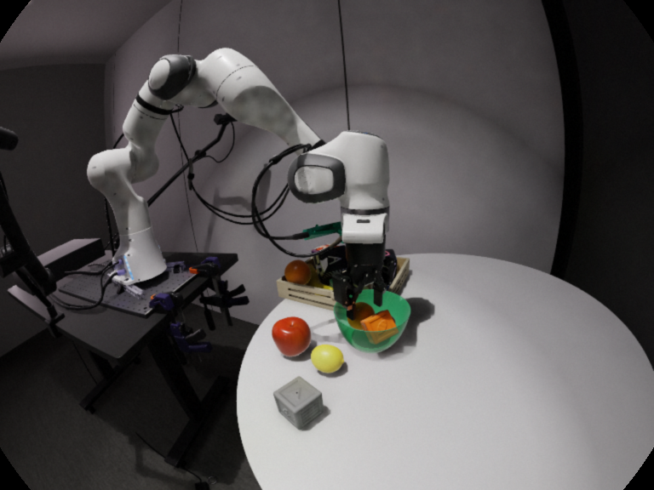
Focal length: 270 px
the point at [490, 19] distance from lens: 66.9 cm
estimated 3D distance, the yellow lemon at [324, 361] to the red apple at [283, 331]: 9.4 cm
the yellow lemon at [324, 361] z-depth: 42.8 cm
distant one of the large orange fruit at [295, 274], the gray cube at [299, 393]: The large orange fruit
farther from lens, the point at [445, 242] or the red apple at [283, 331]: The point at [445, 242]
